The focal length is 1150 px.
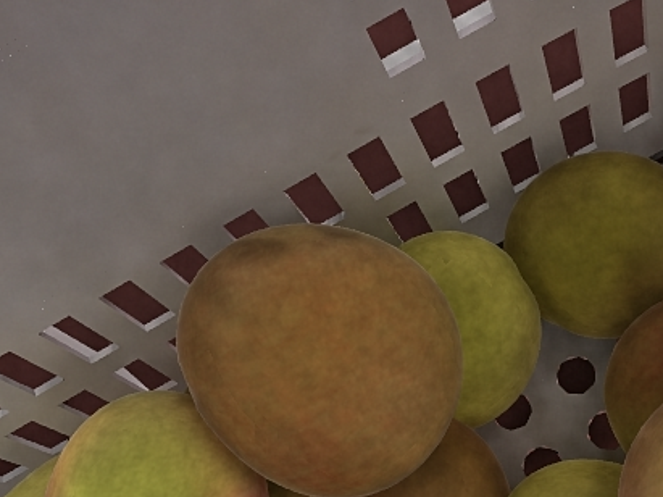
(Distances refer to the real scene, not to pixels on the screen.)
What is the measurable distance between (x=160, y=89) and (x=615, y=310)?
0.131 metres

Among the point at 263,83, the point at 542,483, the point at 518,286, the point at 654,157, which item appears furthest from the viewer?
the point at 654,157

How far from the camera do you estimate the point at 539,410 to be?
319 mm

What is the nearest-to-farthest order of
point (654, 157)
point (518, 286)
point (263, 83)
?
point (263, 83)
point (518, 286)
point (654, 157)

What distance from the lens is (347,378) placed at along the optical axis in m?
0.233

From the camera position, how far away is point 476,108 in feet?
0.881

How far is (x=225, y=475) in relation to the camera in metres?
0.250

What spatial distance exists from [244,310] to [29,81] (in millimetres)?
63

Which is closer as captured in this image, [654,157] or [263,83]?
[263,83]

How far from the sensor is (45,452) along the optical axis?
0.322 meters

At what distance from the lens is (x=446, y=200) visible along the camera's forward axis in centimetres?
30.0

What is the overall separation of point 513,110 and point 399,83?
90 mm

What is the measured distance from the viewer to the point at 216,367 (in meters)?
0.237

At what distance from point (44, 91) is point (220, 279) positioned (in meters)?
0.057

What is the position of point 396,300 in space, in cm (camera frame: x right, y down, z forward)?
(1.4, 1.1, 24.0)

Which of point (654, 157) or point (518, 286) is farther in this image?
point (654, 157)

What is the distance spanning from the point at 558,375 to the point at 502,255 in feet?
0.210

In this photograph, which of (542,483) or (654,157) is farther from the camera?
(654,157)

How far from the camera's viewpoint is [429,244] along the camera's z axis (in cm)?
29.0

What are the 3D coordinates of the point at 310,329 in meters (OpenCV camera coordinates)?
(-0.004, 0.017, 0.233)

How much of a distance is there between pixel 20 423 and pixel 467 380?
0.385 ft

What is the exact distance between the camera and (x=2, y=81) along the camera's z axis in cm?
19.9

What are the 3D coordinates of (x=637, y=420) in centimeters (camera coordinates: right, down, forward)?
(7.2, 4.0, 26.5)
